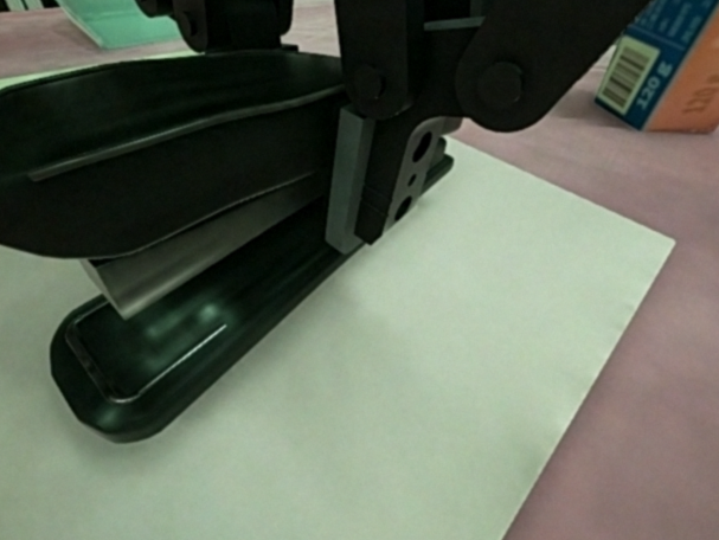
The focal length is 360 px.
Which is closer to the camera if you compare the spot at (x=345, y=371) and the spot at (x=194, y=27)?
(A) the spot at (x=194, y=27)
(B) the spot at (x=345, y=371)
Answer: A
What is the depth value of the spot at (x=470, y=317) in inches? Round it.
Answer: 4 inches
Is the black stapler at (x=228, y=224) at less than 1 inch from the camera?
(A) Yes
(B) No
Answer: B
